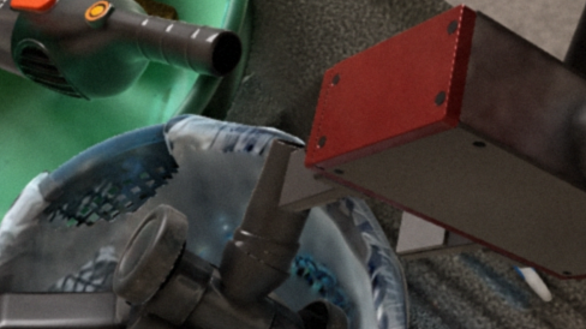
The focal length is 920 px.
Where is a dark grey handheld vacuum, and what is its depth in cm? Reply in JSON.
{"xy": [78, 34], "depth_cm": 73.3}
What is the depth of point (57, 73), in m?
0.764
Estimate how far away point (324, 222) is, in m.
0.583
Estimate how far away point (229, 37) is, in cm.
67.8
